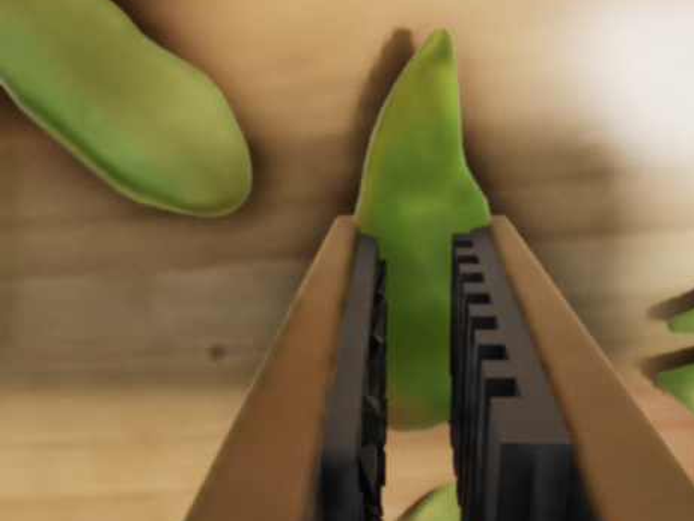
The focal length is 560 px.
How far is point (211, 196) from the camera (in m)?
0.066
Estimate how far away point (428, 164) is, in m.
0.061
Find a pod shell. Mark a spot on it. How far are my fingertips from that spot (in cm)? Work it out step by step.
Where the fingertips would meet: pixel (420, 303), depth ≈ 7.1 cm
Pod shell: pixel (398, 173), depth ≈ 6.1 cm
Ahead = object depth - fingertip depth = 6.1 - 7.1 = -1.0 cm
Right of the fingertips ≈ -0.3 cm
Down from the fingertips ≈ -1.6 cm
Total distance = sqrt(ahead^2 + right^2 + down^2) = sqrt((-1.0)^2 + (-0.3)^2 + (-1.6)^2) = 1.9 cm
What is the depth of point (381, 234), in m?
0.062
